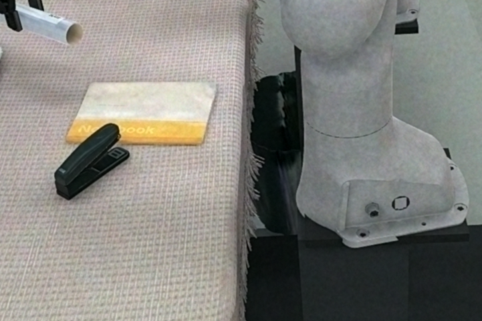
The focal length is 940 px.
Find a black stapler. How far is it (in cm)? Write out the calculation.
Pixel: (93, 166)
Endpoints: (55, 185), (120, 138)
Size in the image = sqrt((120 - 55)^2 + (185 - 138)^2) = 80 px
Real size: about 11.1 cm
Distance from the camera = focal length * real size / size in the image = 940 * 11.1 / 80 = 130.4 cm
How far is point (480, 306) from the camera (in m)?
1.793
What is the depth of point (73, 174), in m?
1.274
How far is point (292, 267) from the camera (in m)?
1.915
